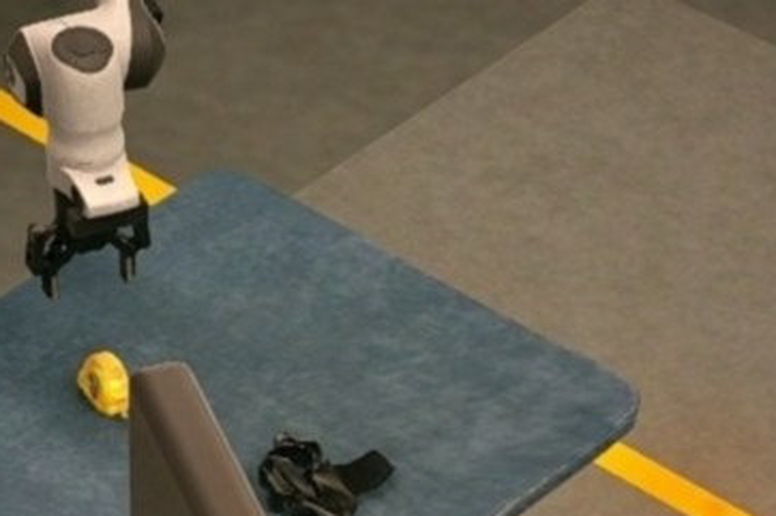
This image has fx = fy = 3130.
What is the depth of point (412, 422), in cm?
377.4
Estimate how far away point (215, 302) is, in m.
3.94
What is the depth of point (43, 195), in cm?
540.6
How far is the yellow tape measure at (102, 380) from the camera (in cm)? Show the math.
True size ~ 7.5 cm
Edges: (102, 351), (102, 413)
Apparent size = 413 - 351 = 62 px
Distance = focal length * true size / apparent size = 3130 * 7.5 / 62 = 378.6 cm
